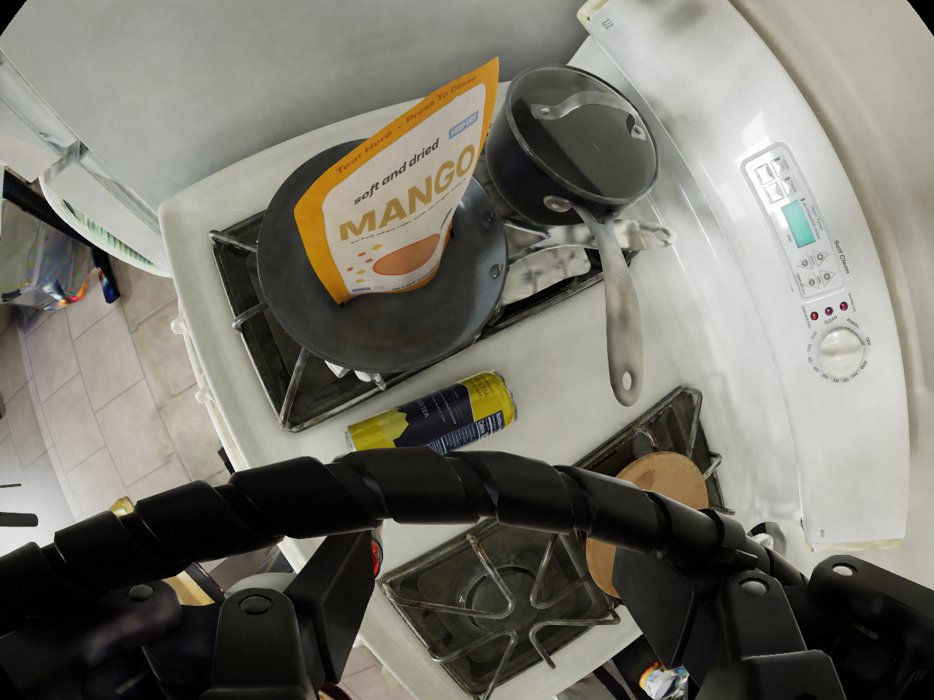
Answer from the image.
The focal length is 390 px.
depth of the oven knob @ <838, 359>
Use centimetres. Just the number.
24.8

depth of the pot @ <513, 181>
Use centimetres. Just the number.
32.8

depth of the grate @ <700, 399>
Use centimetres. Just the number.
41.4

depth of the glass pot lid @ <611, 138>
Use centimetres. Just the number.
30.2

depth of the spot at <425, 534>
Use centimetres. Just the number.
35.6

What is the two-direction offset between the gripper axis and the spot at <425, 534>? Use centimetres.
left: 4.9, down: 13.2

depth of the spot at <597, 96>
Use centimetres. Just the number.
26.5

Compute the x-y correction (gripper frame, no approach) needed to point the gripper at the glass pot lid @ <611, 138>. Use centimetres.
right: 12.4, up: 24.5

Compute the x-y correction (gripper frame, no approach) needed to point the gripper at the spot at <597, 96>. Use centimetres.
right: 10.3, up: 26.5

